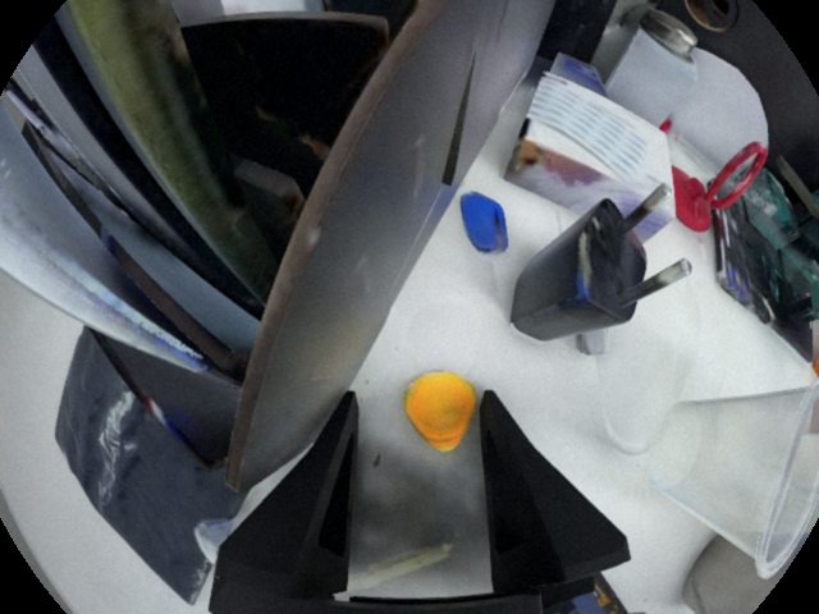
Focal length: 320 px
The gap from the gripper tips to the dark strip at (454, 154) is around 88 millimeters.
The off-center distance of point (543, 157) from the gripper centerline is 58 millimeters to the right.
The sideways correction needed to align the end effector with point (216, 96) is 53 millimeters to the left.
